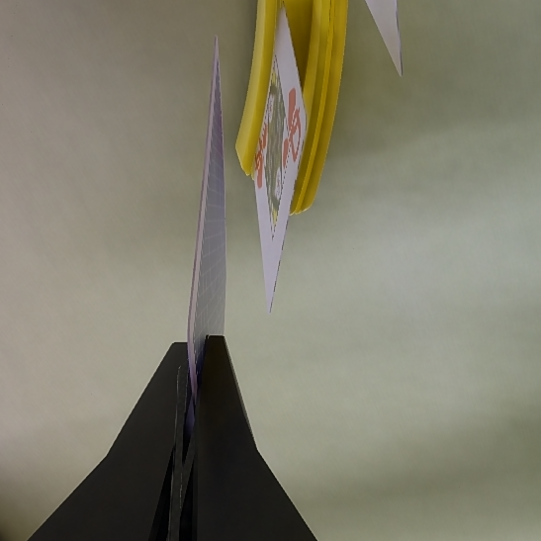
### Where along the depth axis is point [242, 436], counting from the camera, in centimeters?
10.5 centimeters

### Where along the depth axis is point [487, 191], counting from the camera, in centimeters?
34.3 centimeters

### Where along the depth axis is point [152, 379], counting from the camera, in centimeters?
12.1 centimeters

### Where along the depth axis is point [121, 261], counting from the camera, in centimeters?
36.2 centimeters

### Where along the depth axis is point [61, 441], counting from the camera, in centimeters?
43.3 centimeters

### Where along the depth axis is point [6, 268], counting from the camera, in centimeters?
36.3 centimeters

